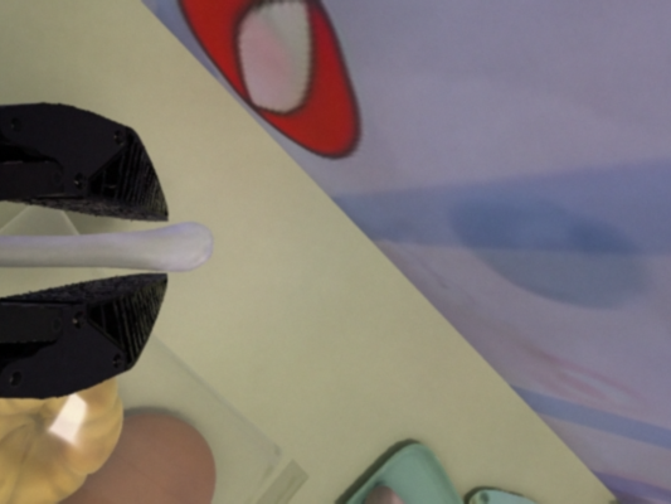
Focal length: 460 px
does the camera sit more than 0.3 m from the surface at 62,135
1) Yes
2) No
2
